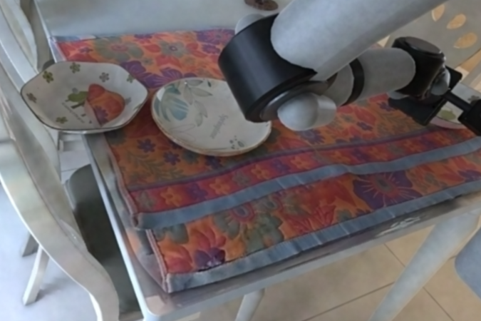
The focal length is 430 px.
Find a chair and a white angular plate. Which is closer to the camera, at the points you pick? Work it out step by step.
Chair: at (73, 211), depth ≈ 91.7 cm
White angular plate: at (56, 105), depth ≈ 71.0 cm
Compare the depths: 71.0 < 91.7
Closer: white angular plate
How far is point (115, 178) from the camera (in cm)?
59.6
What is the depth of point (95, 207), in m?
0.905
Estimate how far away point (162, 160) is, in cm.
64.3
